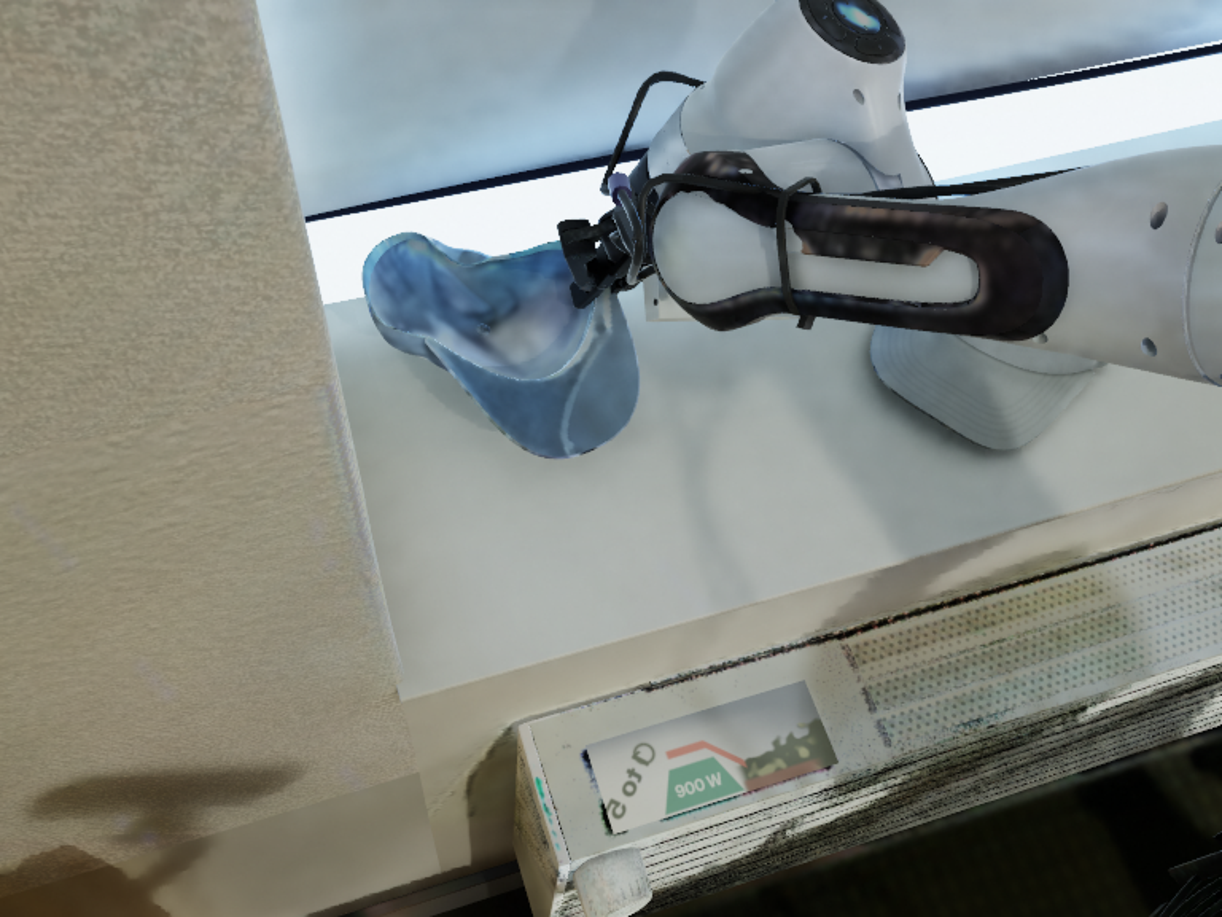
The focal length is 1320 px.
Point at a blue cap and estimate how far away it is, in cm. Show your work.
Position in the image: (570, 395)
Endpoints: (399, 232), (631, 418)
Apparent size = √((631 - 399)² + (418 - 232)²) = 297 px
Real size ≈ 23.3 cm
Distance = focal length · real size / apparent size = 1320 · 23.3 / 297 = 103.6 cm
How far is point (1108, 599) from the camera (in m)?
1.210
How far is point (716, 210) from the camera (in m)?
0.708
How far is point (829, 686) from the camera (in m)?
1.149
